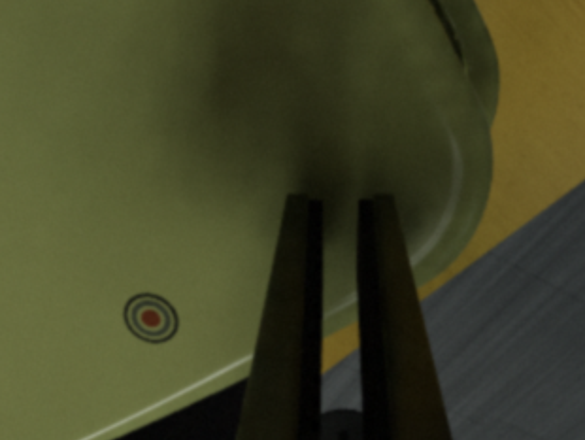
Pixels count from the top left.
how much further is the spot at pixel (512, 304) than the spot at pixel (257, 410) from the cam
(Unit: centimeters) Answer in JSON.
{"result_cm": 153.9}
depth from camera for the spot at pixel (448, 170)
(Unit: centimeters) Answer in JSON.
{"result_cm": 14.4}
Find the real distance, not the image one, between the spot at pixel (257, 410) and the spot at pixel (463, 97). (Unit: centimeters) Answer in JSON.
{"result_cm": 7.8}
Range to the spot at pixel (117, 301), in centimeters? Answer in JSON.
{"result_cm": 17.5}
